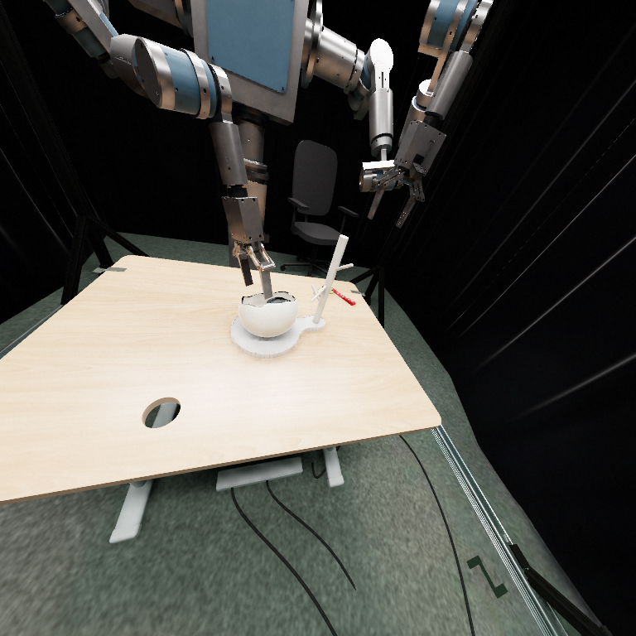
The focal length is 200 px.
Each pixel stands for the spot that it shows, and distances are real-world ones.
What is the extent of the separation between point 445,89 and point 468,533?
1.452 meters

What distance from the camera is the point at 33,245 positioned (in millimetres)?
1100

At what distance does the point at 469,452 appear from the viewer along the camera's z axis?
1.062 meters

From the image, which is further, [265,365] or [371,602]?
[371,602]

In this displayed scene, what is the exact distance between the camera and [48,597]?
0.498 meters

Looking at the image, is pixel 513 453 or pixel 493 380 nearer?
pixel 513 453

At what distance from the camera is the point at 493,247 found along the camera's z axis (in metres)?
1.338

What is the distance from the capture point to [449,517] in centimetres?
82.2

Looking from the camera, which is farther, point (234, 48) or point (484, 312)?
point (484, 312)

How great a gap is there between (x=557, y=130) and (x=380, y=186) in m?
1.458

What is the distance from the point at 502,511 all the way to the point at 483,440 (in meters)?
0.290

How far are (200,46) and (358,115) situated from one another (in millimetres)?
511

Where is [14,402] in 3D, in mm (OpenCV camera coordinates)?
(-432, 121, 277)

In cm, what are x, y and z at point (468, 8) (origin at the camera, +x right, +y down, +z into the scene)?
(26.5, -54.6, 34.4)

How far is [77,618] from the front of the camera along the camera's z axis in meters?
0.487

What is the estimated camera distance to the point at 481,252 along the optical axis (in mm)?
1404

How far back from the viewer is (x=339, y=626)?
566 mm
